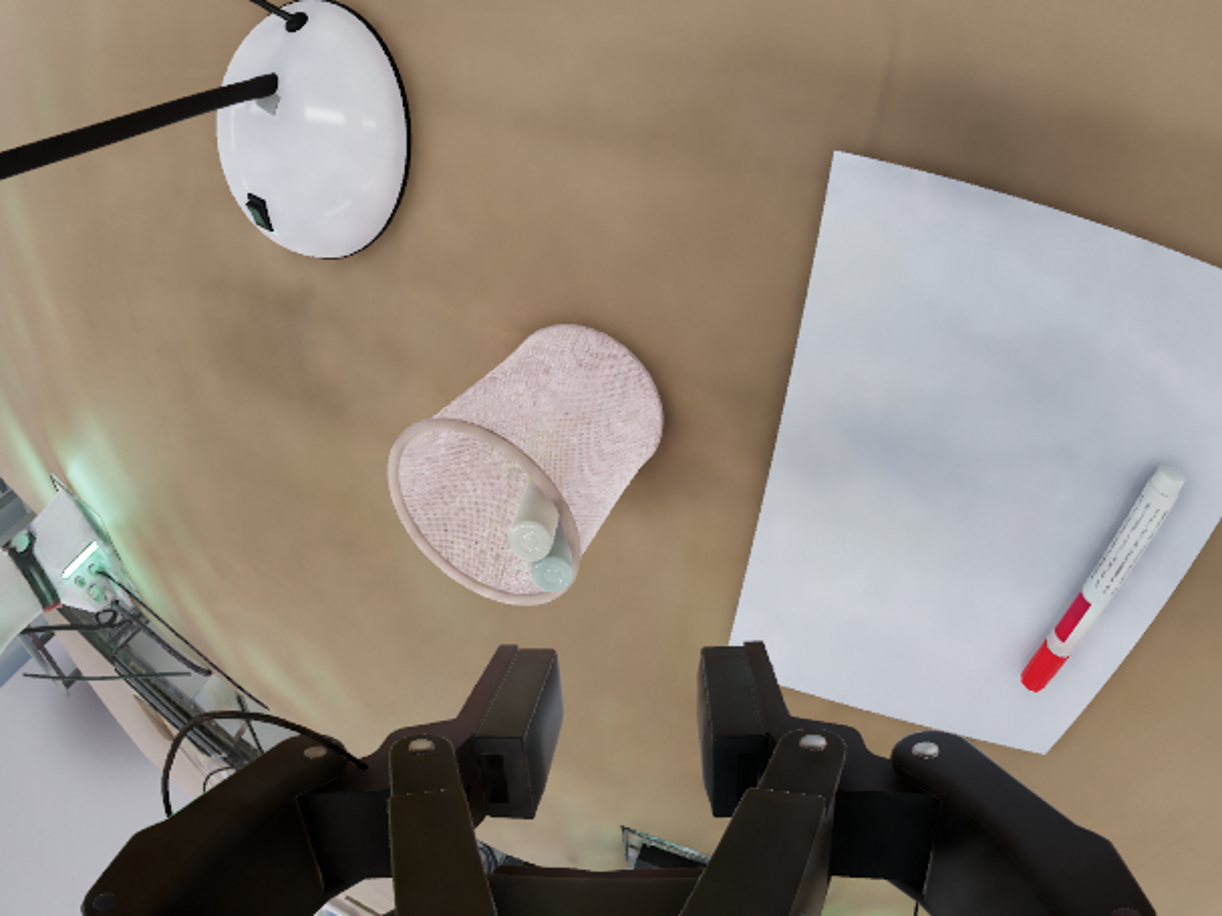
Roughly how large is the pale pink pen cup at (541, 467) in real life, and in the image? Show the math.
True size ≈ 12.8 cm
Endpoints: (426, 555), (653, 383)
Size in pixels = √((653 − 426)² + (555 − 383)²) = 285 px
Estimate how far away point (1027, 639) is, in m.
0.316
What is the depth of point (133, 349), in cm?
48.2
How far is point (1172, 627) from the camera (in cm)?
28.5
